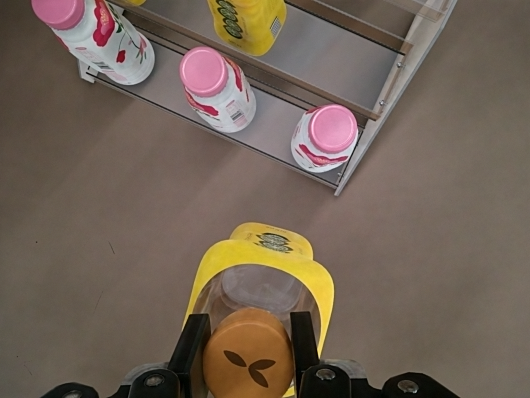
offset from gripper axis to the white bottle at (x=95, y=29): left by 0.157 metres, up by 0.145 metres
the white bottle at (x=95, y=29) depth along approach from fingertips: 0.306 metres
